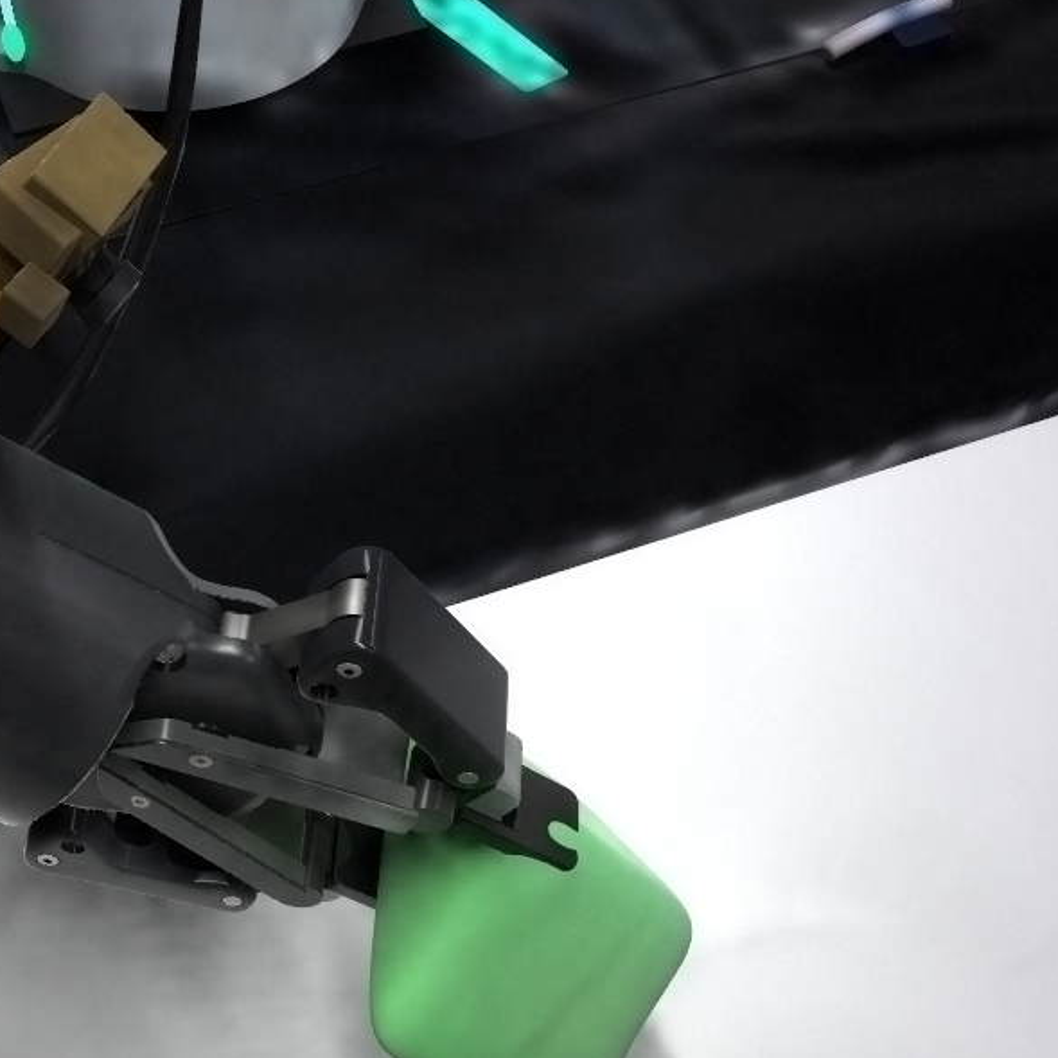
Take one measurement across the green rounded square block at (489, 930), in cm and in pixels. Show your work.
True size ~ 8.0 cm
Opposite edges: (379, 875), (651, 1012)
Apparent size = sqrt((651 - 379)**2 + (1012 - 875)**2) = 305 px
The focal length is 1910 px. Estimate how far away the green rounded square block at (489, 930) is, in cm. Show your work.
Distance from the camera = focal length * true size / apparent size = 1910 * 8.0 / 305 = 50.1 cm
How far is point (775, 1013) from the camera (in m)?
0.570
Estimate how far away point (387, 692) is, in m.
0.395
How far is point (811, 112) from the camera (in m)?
0.726
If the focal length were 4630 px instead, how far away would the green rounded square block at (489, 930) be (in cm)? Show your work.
Distance from the camera = focal length * true size / apparent size = 4630 * 8.0 / 305 = 121.4 cm
